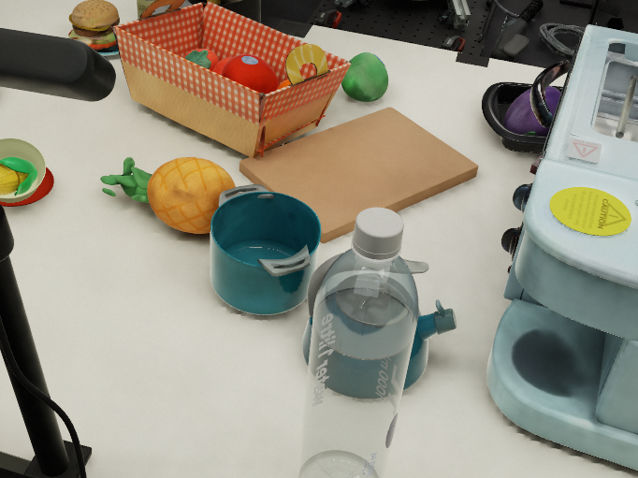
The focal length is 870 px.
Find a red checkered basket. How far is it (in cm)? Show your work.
Position in the image: (298, 104)
Edges: (122, 24), (321, 119)
Apparent size = sqrt((321 - 122)**2 + (119 - 24)**2) = 221 px
Real size ~ 29.1 cm
Depth = focal length * real size / apparent size = 870 * 29.1 / 221 = 114.6 cm
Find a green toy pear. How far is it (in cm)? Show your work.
Position in the image: (359, 83)
Edges: (359, 101), (374, 54)
Apparent size = sqrt((374 - 359)**2 + (101 - 54)**2) = 49 px
Real size ~ 6.7 cm
Depth = focal length * real size / apparent size = 870 * 6.7 / 49 = 119.0 cm
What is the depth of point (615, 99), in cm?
101.8
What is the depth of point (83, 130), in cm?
115.0
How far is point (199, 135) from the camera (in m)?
1.154
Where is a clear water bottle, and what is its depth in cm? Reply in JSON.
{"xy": [374, 313], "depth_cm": 56.2}
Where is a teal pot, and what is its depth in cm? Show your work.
Position in the image: (257, 234)
Edges: (252, 314), (271, 191)
Apparent size = sqrt((271 - 252)**2 + (314 - 191)**2) = 124 px
Real size ~ 13.5 cm
Depth = focal length * real size / apparent size = 870 * 13.5 / 124 = 94.7 cm
